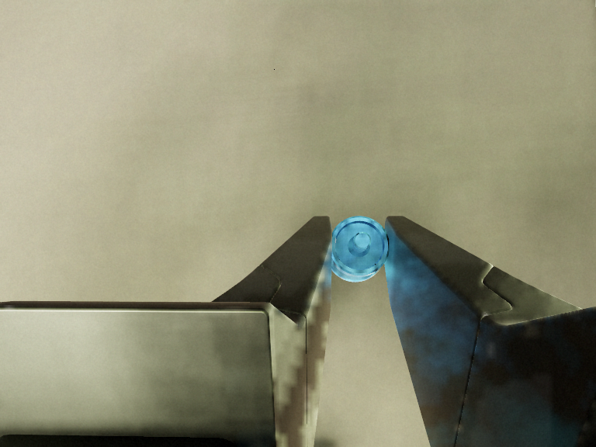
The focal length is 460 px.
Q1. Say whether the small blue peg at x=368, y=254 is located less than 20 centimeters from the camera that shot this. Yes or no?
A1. yes

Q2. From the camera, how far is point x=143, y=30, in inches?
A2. 7.2 inches.

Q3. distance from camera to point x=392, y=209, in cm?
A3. Looks like 16.7 centimeters.

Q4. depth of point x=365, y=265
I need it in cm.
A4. Roughly 10.4 centimeters from the viewpoint.

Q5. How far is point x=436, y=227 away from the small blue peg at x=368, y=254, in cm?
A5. Just about 6.9 centimeters.

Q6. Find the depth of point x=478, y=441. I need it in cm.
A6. Its depth is about 6.3 centimeters.

